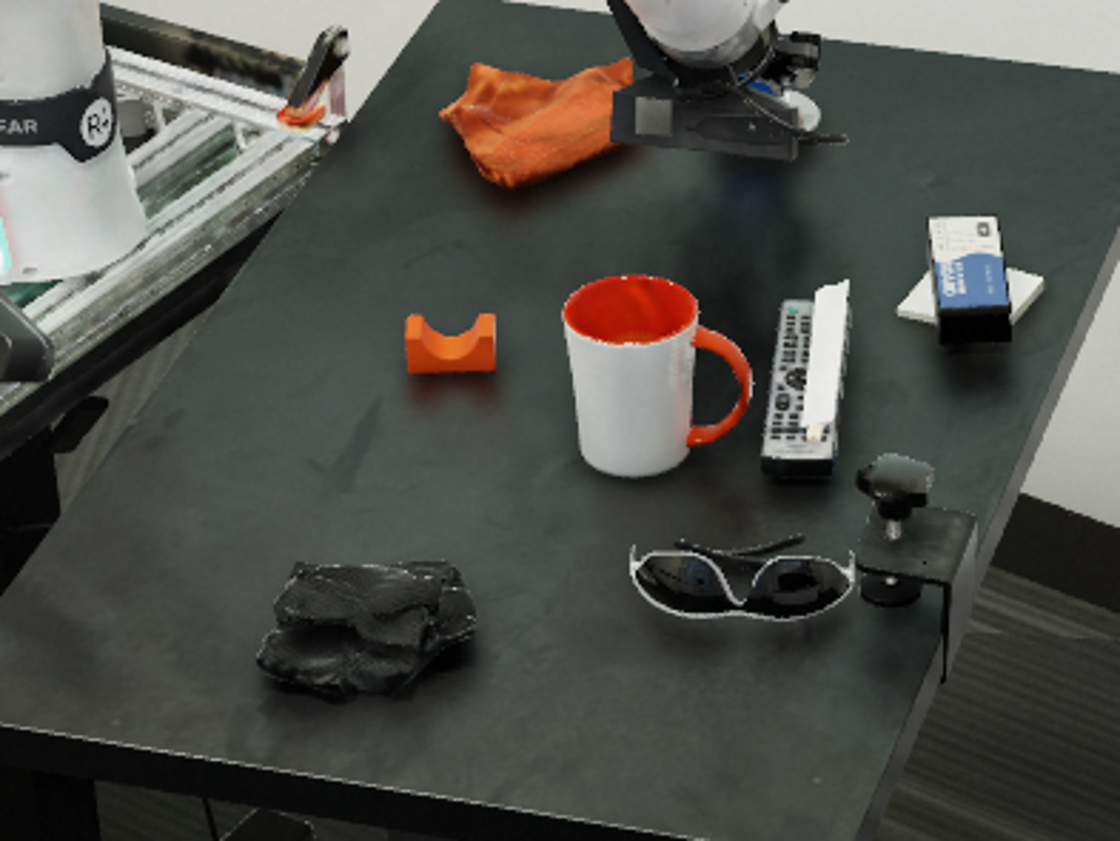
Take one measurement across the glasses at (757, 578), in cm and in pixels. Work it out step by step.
Physical span ≈ 13.9 cm
Endpoints: (635, 584), (851, 574)
Span in the image = √((851 - 635)² + (584 - 574)²) = 216 px
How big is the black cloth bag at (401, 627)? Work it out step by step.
Physical span ≈ 13.3 cm
Endpoints: (270, 630), (475, 626)
Span in the image = √((475 - 270)² + (630 - 626)²) = 205 px
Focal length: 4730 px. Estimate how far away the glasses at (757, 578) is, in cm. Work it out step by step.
Depth = focal length × physical span / span in the image = 4730 × 13.9 / 216 = 304.4 cm
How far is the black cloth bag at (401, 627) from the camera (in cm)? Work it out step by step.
Depth = focal length × physical span / span in the image = 4730 × 13.3 / 205 = 306.9 cm
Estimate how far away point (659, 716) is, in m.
2.934
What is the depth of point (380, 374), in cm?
329.1
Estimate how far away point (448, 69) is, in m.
3.674
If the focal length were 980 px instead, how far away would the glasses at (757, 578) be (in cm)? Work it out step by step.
Depth = focal length × physical span / span in the image = 980 × 13.9 / 216 = 63.1 cm
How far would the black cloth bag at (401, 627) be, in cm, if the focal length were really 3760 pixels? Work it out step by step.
Depth = focal length × physical span / span in the image = 3760 × 13.3 / 205 = 243.9 cm
